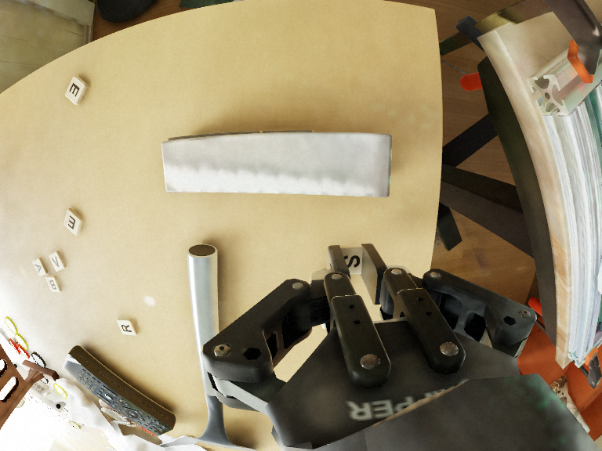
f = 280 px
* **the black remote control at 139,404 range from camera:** 24 centimetres.
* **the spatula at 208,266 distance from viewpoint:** 18 centimetres.
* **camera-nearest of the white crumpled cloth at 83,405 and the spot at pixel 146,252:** The spot at pixel 146,252.
